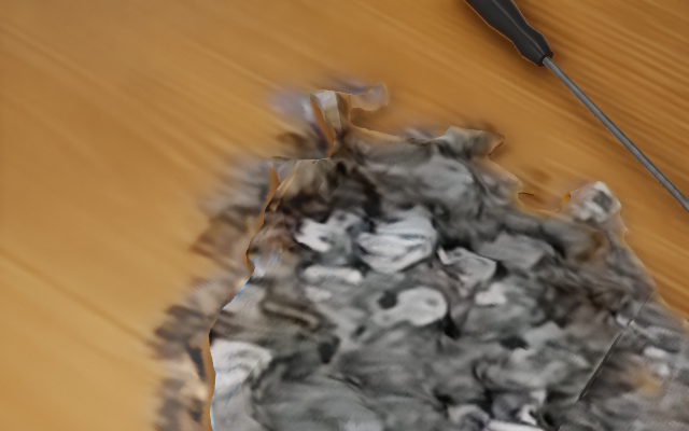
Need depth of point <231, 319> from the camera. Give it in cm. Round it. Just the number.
43

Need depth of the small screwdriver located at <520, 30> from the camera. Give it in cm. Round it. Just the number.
47

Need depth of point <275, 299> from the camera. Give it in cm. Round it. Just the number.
43

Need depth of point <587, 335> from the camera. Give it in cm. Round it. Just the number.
42

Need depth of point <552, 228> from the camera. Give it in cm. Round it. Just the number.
44

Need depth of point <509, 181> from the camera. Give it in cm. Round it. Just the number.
45

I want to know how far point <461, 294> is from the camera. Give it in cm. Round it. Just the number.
43

